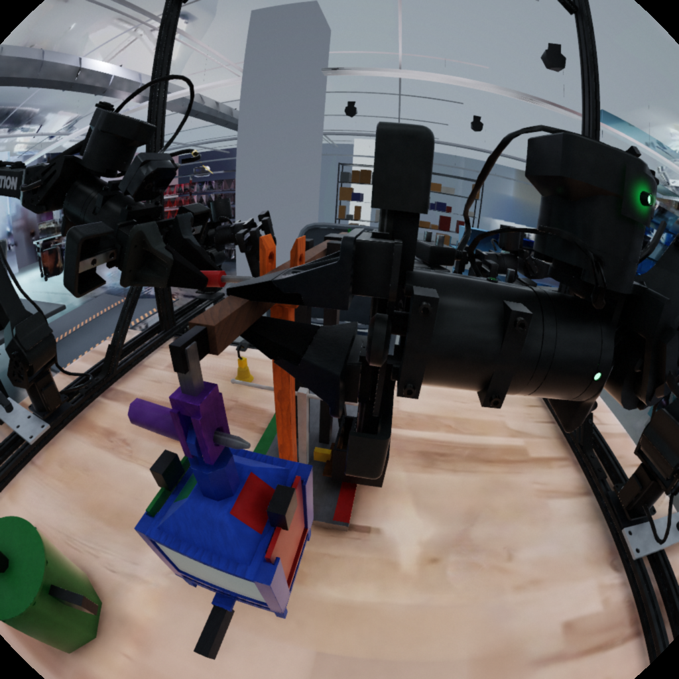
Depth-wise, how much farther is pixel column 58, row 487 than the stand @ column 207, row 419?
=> 144 mm
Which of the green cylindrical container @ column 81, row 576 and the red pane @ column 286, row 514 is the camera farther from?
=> the green cylindrical container
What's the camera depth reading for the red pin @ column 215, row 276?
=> 239 mm
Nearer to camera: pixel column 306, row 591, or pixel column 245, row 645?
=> pixel column 245, row 645
